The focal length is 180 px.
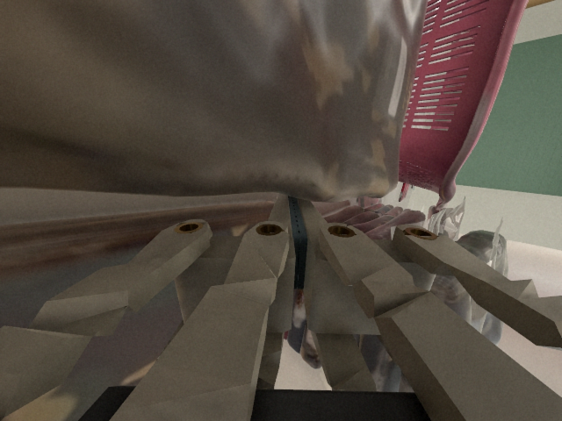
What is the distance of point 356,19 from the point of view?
0.258 ft

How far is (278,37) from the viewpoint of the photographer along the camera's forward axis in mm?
41

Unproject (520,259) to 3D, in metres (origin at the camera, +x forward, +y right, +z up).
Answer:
(0.663, 0.896, -0.183)

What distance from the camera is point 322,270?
0.039 metres

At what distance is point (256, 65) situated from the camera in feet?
0.110

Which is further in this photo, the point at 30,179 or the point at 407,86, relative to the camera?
the point at 407,86

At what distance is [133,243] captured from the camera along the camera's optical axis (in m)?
0.096

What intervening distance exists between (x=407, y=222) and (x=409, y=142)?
0.120 metres

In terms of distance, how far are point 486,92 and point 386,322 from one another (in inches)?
10.98

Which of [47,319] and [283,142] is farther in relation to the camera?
[283,142]

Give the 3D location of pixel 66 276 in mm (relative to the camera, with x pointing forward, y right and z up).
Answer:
(80, -97, -30)

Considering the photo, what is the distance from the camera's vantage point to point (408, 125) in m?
0.248

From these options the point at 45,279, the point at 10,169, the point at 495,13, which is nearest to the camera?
the point at 10,169

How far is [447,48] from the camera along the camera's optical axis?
0.214 m

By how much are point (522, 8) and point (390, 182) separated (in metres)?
0.219

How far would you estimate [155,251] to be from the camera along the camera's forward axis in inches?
1.29

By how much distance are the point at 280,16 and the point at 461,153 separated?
10.34 inches

